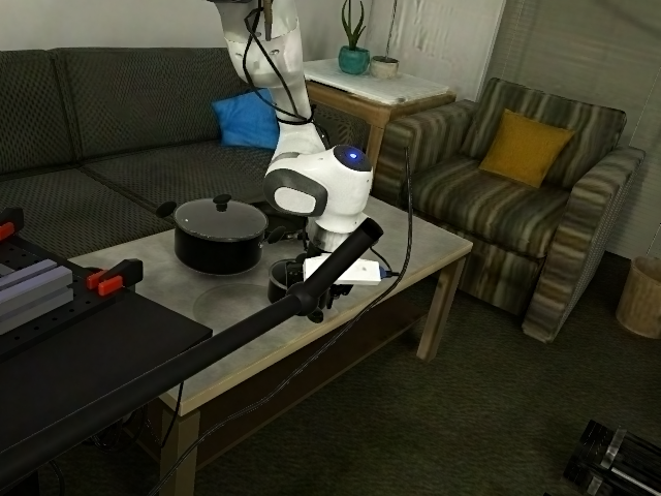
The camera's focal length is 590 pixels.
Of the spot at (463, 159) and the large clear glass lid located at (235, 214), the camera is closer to the large clear glass lid located at (235, 214).
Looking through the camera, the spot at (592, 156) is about 2.44 m away.
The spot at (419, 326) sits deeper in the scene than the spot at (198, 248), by 0.82 m.
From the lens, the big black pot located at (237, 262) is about 1.44 m away.
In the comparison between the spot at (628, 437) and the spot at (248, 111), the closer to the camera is the spot at (628, 437).
